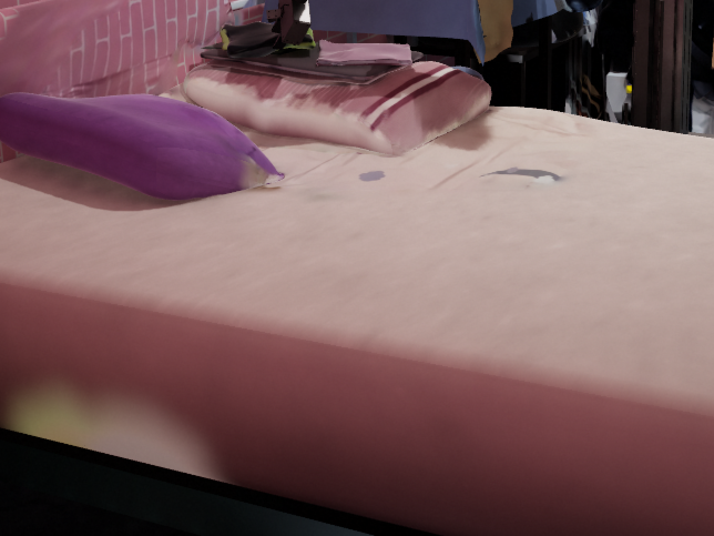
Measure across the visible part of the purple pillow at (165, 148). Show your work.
Physical size ≈ 58.1 cm
Edge pixels: (4, 94), (270, 183)
Size in the image = √((270 - 4)² + (183 - 94)²) = 280 px
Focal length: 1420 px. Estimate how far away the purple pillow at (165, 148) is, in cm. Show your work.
Depth = focal length × physical size / size in the image = 1420 × 58.1 / 280 = 294.6 cm
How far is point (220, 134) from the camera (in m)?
3.053
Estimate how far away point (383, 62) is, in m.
3.437
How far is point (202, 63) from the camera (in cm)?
354.1
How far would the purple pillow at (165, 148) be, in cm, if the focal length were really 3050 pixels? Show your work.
Depth = focal length × physical size / size in the image = 3050 × 58.1 / 280 = 632.9 cm
